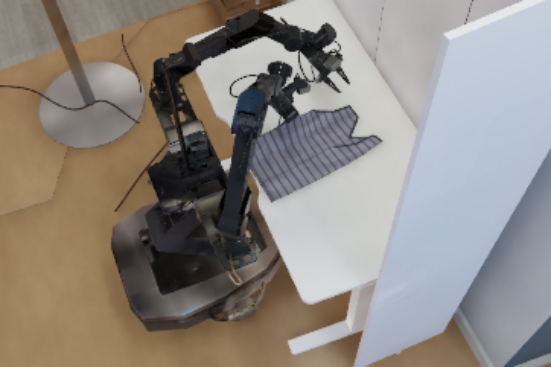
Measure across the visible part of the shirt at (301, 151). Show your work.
Real size ≈ 40.4 cm
Edge pixels: (256, 176), (357, 121)
Size in the image = √((357 - 256)² + (176 - 121)²) = 115 px
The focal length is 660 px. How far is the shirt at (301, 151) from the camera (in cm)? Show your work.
Distance = focal length × real size / size in the image = 660 × 40.4 / 115 = 231.9 cm
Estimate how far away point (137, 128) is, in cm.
334.6
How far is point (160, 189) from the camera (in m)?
2.277
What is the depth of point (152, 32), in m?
3.633
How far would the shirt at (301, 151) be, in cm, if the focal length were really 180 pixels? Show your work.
Distance = focal length × real size / size in the image = 180 × 40.4 / 115 = 63.2 cm
